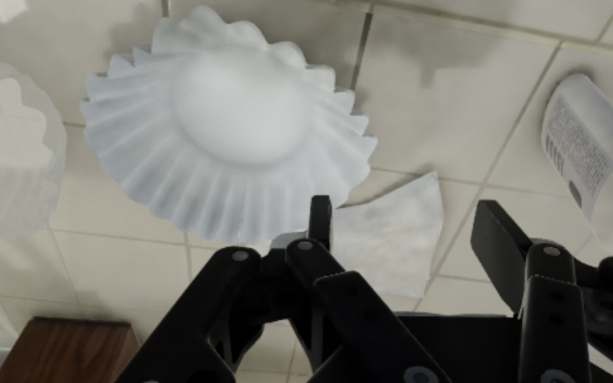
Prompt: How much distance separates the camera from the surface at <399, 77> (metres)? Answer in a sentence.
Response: The surface at <399, 77> sits 0.259 m from the camera.

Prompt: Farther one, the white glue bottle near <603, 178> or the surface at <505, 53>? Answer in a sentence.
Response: Given the white glue bottle near <603, 178> and the surface at <505, 53>, the farther one from the lens is the surface at <505, 53>.

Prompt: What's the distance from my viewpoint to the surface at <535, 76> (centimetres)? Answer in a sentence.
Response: The surface at <535, 76> sits 25.3 cm from the camera.

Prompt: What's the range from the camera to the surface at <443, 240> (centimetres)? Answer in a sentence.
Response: In this image, the depth of the surface at <443, 240> is roughly 35.3 cm.

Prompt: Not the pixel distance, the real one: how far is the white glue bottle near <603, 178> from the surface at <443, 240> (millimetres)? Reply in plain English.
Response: Straight-line distance, the white glue bottle near <603, 178> to the surface at <443, 240>: 159 mm.

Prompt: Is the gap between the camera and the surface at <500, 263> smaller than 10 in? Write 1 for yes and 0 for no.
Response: 1

